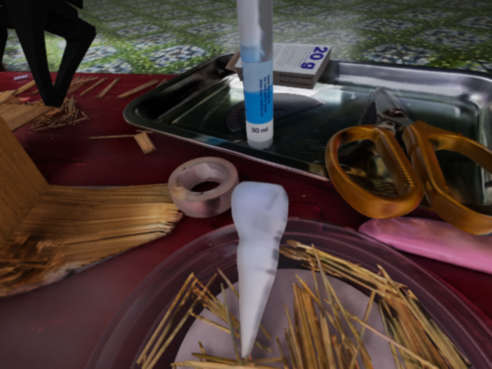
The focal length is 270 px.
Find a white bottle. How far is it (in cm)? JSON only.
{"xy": [249, 202], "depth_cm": 14.2}
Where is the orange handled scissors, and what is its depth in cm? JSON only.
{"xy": [426, 167], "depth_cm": 14.9}
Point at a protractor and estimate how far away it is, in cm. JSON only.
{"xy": [293, 106], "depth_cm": 27.3}
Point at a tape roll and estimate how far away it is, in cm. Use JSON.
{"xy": [181, 188], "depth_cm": 17.5}
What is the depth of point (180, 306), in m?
0.123
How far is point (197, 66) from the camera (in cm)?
32.6
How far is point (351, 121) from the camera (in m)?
0.247
